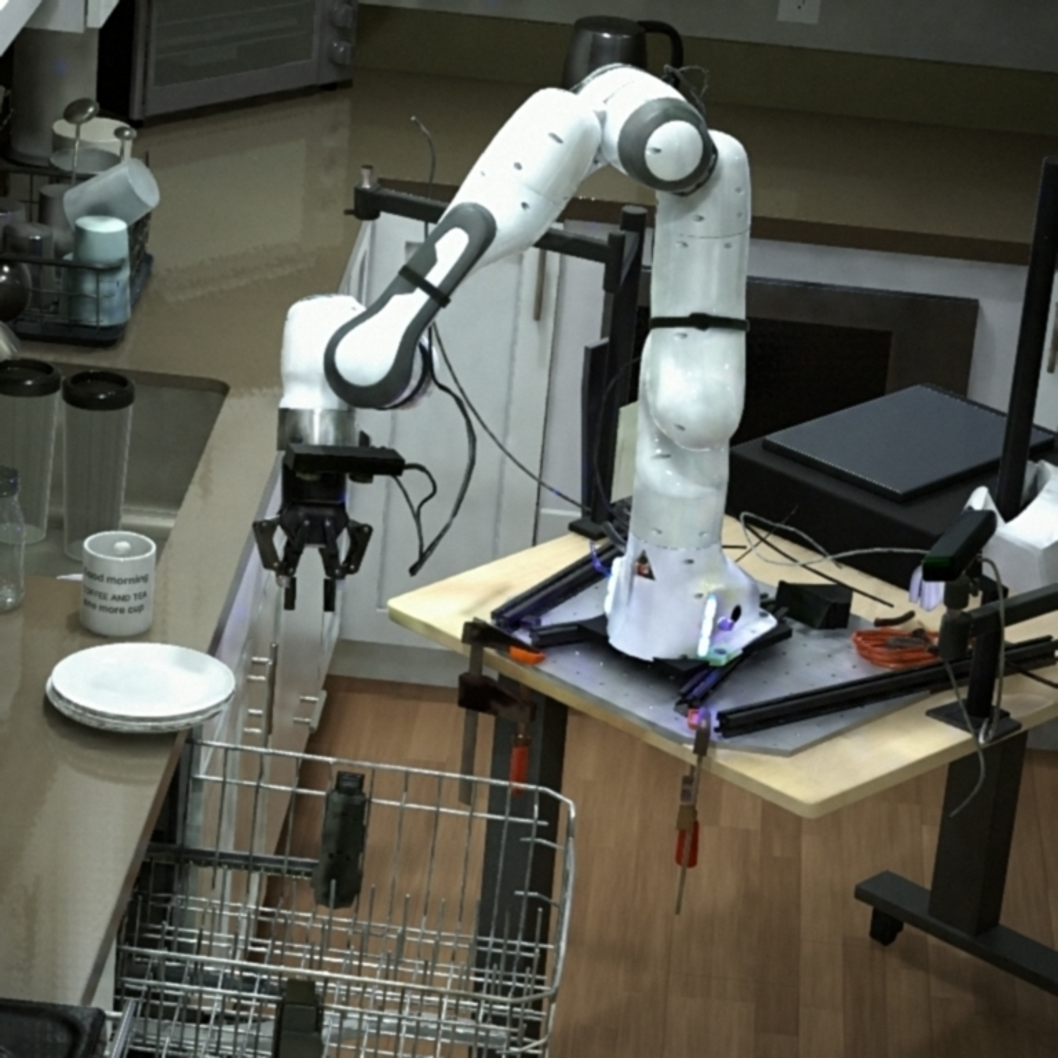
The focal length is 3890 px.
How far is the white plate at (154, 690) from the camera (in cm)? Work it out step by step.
Real span ≈ 20.0 cm
Edges: (51, 681), (235, 681)
Apparent span = 235 - 51 = 184 px
Depth = focal length * real span / apparent span = 3890 * 20.0 / 184 = 422.8 cm
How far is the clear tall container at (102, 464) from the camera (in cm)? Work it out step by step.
Real span ≈ 8.3 cm
Edges: (63, 464), (126, 464)
Apparent span = 126 - 63 = 63 px
Depth = focal length * real span / apparent span = 3890 * 8.3 / 63 = 512.5 cm
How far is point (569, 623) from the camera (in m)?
4.709
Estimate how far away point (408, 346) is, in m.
4.289
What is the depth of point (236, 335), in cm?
538.5
